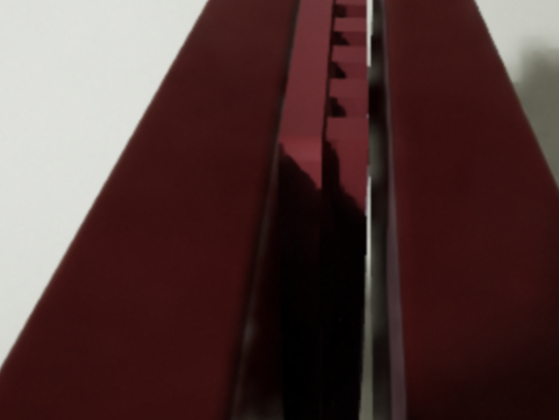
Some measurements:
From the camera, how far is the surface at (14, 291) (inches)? 6.8
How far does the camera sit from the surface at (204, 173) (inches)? 1.3
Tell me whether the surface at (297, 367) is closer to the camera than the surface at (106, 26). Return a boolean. True
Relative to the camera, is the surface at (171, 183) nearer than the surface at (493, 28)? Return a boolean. True
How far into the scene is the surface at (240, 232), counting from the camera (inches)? 1.2
